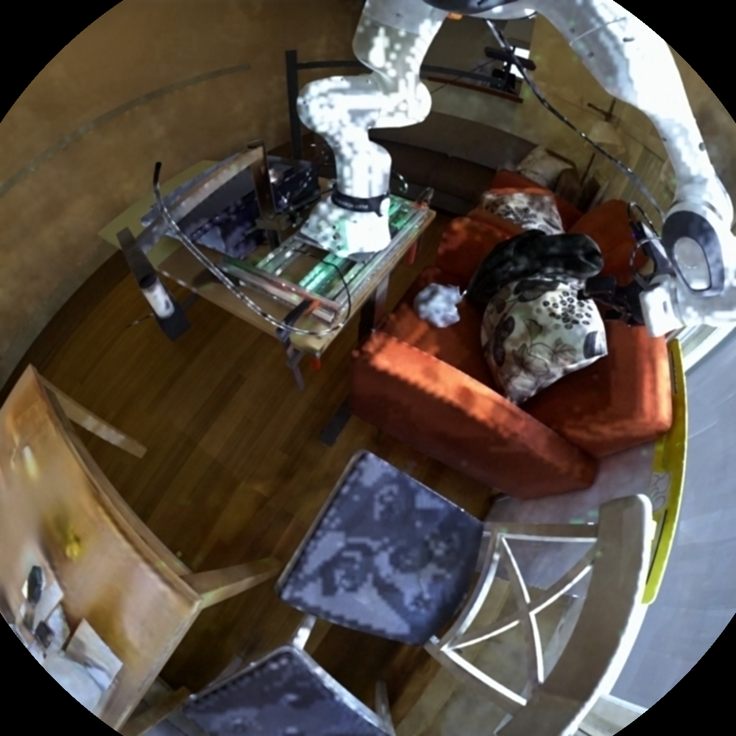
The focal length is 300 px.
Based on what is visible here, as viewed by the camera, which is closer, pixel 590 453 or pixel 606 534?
pixel 606 534

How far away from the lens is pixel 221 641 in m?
0.76

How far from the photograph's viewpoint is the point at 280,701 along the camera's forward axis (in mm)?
391

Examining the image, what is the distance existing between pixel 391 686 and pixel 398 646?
0.653ft

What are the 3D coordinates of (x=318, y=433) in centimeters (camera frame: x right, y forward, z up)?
(-20.8, 126.1, -27.7)

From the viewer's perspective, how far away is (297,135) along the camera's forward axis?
778mm

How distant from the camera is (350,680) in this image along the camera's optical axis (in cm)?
71.8

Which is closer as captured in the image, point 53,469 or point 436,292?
point 53,469

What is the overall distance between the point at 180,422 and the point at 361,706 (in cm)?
134.9

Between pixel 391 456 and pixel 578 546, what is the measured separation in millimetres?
821

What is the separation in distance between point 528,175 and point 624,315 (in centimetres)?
188.5

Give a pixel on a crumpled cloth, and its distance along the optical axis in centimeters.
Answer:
(442,311), 90.8 centimeters

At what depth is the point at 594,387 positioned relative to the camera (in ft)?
1.91

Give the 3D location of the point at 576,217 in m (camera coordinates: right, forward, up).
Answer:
(1.135, 1.246, 0.819)

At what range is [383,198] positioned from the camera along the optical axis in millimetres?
565

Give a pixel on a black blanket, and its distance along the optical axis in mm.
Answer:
(493, 276), 820 mm

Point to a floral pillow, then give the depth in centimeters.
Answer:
[543, 313], 66.9 centimeters

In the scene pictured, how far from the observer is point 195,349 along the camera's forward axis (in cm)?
146.5

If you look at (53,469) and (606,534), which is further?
(53,469)

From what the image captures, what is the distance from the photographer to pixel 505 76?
59.1 centimetres
